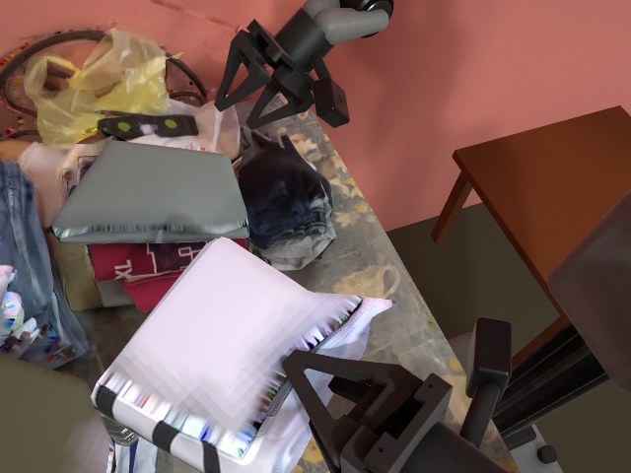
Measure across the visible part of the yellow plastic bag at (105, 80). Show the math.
Real size: about 21.7 cm
Edge pixels: (34, 104), (165, 61)
Size in pixels = sqrt((165 - 34)^2 + (104 - 61)^2) = 138 px
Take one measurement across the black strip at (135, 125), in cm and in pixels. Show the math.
Real size: about 15.4 cm
Edge pixels: (99, 125), (196, 125)
Size in pixels = 196 - 99 = 97 px
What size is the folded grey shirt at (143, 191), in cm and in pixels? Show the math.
Real size: about 22.0 cm
Edge pixels: (72, 192), (240, 190)
Size in pixels = sqrt((240 - 72)^2 + (192 - 190)^2) = 168 px
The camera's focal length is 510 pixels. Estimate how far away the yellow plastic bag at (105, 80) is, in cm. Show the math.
Distance from the camera = focal length * real size / size in pixels = 510 * 21.7 / 138 = 80.2 cm
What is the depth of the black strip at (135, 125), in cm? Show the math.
Distance from the camera = focal length * real size / size in pixels = 510 * 15.4 / 97 = 81.0 cm
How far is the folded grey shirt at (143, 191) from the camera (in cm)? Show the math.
Distance from the camera = focal length * real size / size in pixels = 510 * 22.0 / 168 = 66.8 cm
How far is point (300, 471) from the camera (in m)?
0.649
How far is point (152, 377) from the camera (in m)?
0.345
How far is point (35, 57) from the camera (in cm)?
80.8
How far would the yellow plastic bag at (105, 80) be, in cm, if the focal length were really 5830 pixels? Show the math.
Distance from the camera = focal length * real size / size in pixels = 5830 * 21.7 / 138 = 916.7 cm
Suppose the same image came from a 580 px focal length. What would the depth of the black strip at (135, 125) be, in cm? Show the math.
Distance from the camera = focal length * real size / size in pixels = 580 * 15.4 / 97 = 92.1 cm
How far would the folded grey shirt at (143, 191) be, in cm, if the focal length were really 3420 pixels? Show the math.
Distance from the camera = focal length * real size / size in pixels = 3420 * 22.0 / 168 = 447.9 cm
